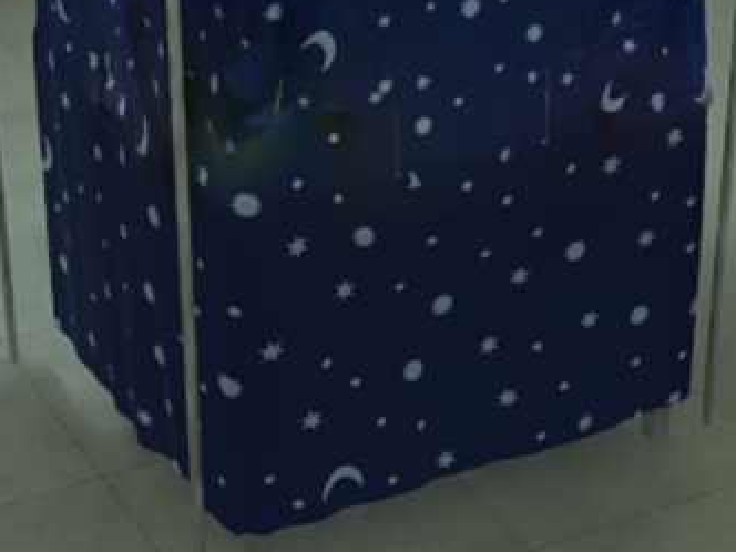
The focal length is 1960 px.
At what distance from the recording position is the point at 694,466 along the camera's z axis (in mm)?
3840

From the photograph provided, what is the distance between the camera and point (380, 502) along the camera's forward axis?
3.73m

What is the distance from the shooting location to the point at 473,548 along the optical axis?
3602 millimetres

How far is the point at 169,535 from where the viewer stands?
3.64 metres

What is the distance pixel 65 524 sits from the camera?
3667mm

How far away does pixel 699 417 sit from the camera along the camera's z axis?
13.108 feet

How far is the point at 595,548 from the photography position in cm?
360.3
